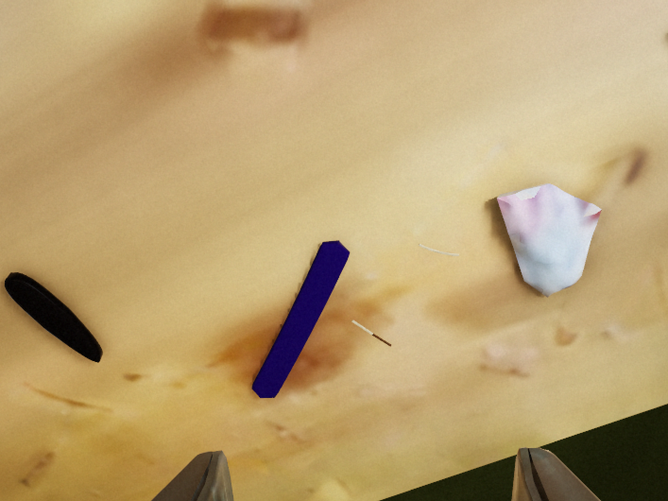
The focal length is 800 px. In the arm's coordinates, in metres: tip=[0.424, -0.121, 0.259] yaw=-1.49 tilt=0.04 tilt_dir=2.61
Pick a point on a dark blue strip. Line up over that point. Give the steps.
Dark blue strip: at (291, 349)
Where the gripper would land: (377, 57)
Error right in the picture ≈ -0.035 m
Error up in the picture ≈ -0.109 m
Picture right, in the arm's axes = (cos(yaw), sin(yaw)) = (cos(-1.49), sin(-1.49)) = (0.081, -0.997)
Picture up, in the arm's axes = (-sin(yaw), cos(yaw)) = (0.997, 0.081)
Move = error right × picture right + error up × picture up = -0.035 × (0.081, -0.997) + (-0.109) × (0.997, 0.081) = (-0.112, 0.026) m
Target = tip + move = (0.424, -0.121) + (-0.112, 0.026) = (0.312, -0.095) m
Length of the move = √((-0.112)² + 0.026²) = 0.115 m
Lined up to begin with (within 0.02 m)? 0.115 ≥ 0.02, so no
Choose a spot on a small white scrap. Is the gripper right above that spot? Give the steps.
Small white scrap: at (559, 252)
Where the gripper would land: (377, 57)
Error right in the picture ≈ 0.060 m
Error up in the picture ≈ -0.063 m
Picture right, in the arm's axes = (cos(yaw), sin(yaw)) = (cos(-1.49), sin(-1.49)) = (0.081, -0.997)
Picture up, in the arm's axes = (-sin(yaw), cos(yaw)) = (0.997, 0.081)
Move = error right × picture right + error up × picture up = 0.060 × (0.081, -0.997) + (-0.063) × (0.997, 0.081) = (-0.058, -0.065) m
Target = tip + move = (0.424, -0.121) + (-0.058, -0.065) = (0.366, -0.186) m
Length of the move = √((-0.058)² + (-0.065)²) = 0.087 m
Lined up (within 0.02 m)? 0.087 ≥ 0.02, so no
